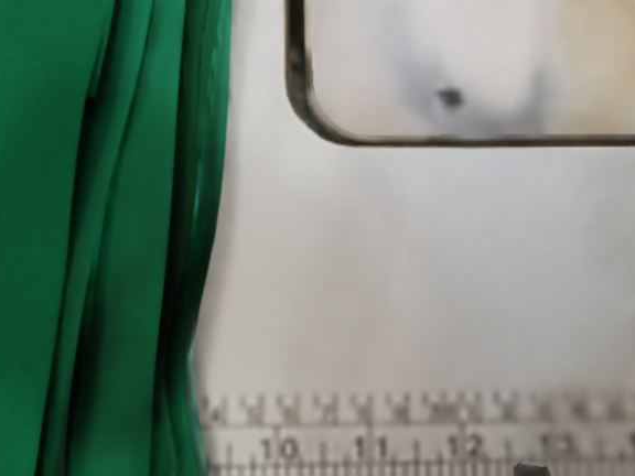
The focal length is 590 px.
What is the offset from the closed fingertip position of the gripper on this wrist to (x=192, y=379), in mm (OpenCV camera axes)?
(-39, -5, 63)

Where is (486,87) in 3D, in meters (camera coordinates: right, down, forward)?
(0.050, -0.045, 0.172)

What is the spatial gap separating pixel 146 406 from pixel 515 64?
141 mm

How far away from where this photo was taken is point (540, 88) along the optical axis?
171 mm

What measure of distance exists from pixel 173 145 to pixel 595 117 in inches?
4.80

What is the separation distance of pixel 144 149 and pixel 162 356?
0.181ft

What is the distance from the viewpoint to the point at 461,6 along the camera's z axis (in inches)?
6.86

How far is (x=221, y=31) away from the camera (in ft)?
0.55

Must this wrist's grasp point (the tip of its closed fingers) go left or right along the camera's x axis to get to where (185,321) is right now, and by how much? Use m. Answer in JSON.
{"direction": "left", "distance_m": 0.041}

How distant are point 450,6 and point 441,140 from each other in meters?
0.04

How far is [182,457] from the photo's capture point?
157 mm

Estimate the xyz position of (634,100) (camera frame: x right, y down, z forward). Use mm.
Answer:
(94, -41, 171)

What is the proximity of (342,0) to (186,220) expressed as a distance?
8.1cm

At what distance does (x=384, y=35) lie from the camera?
0.17 m

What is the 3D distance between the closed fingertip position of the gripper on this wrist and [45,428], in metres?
0.09

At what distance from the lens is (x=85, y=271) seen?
0.15 meters

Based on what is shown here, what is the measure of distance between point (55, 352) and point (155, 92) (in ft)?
0.24

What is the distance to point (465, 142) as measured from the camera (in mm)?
171

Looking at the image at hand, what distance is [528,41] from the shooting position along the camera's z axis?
0.17 m

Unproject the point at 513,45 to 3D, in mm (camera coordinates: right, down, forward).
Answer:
(59, -58, 173)

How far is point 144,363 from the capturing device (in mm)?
152
